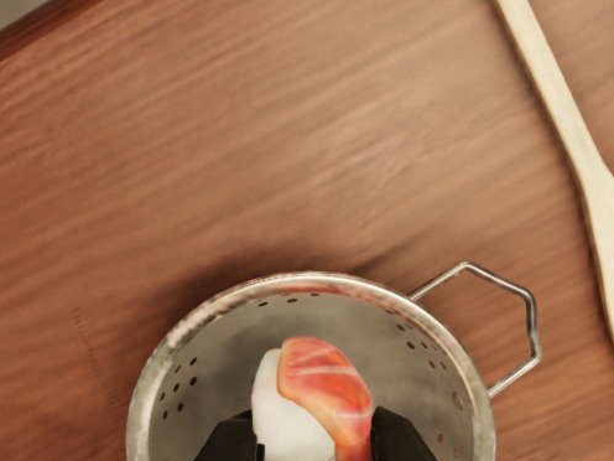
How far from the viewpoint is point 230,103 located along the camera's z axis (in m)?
0.214

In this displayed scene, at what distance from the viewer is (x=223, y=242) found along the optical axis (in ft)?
0.732

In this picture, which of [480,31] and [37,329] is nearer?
[480,31]

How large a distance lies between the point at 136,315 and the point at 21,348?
38 mm

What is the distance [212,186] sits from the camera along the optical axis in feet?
0.720

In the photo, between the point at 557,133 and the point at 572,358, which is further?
the point at 572,358

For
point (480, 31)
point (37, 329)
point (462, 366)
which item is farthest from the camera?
point (37, 329)

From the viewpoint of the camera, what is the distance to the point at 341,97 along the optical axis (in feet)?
0.699

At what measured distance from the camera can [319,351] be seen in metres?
0.182

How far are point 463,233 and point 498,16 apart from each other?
6.4 cm

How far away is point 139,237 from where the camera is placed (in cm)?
22.3

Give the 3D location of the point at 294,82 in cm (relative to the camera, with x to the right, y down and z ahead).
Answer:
(-0.4, -4.3, 21.2)

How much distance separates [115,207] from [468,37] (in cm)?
11.5

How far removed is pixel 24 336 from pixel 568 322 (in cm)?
17.0

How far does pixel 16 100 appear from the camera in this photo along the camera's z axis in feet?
0.702

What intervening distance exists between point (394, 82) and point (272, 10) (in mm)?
40

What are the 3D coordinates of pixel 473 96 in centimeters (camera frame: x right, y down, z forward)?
(4.9, -3.9, 21.3)

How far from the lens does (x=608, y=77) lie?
0.693ft

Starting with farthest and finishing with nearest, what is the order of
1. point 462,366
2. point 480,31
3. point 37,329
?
point 37,329 > point 480,31 > point 462,366

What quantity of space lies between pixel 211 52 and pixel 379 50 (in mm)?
49

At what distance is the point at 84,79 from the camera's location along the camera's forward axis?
0.212 meters

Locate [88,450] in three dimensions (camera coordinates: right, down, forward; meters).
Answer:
(-0.070, 0.071, 0.239)

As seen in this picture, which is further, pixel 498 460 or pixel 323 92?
pixel 498 460
